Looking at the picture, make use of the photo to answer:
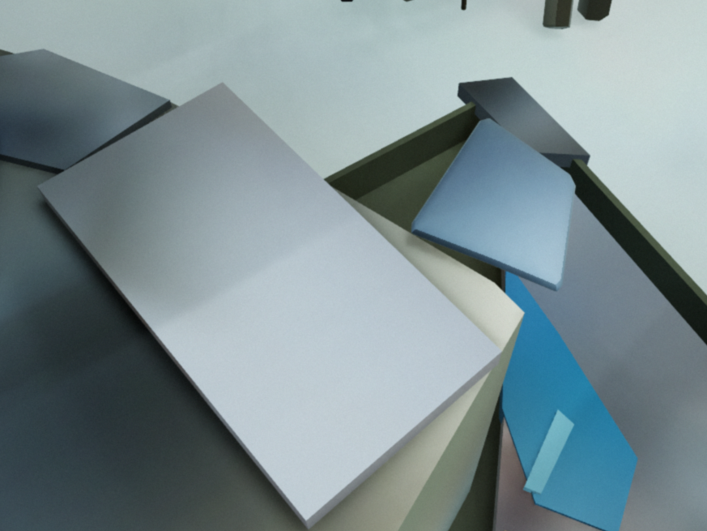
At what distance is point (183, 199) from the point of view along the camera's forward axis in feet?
0.834

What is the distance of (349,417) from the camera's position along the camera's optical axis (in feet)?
0.661

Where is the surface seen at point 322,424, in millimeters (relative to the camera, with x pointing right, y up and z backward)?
(-9, -45, -200)

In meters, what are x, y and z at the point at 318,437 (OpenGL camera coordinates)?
(-0.010, -0.048, -0.198)

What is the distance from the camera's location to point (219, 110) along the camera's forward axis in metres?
0.282

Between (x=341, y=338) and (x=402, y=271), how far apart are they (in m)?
0.032

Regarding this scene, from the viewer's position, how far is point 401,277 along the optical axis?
231 millimetres

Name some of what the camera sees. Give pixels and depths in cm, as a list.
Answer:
- long flat board (226, 305): 22.6 cm

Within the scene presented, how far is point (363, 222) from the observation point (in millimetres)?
245

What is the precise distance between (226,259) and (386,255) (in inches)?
2.12

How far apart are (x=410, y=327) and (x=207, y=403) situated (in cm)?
6.6

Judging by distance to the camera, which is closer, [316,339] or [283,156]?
[316,339]

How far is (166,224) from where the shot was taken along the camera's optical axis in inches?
9.73

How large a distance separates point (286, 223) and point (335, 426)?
78 millimetres

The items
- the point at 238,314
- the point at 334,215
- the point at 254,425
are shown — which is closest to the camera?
the point at 254,425

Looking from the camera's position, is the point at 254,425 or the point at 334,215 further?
the point at 334,215

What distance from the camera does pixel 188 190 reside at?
0.257 metres

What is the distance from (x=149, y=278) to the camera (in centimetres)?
23.3
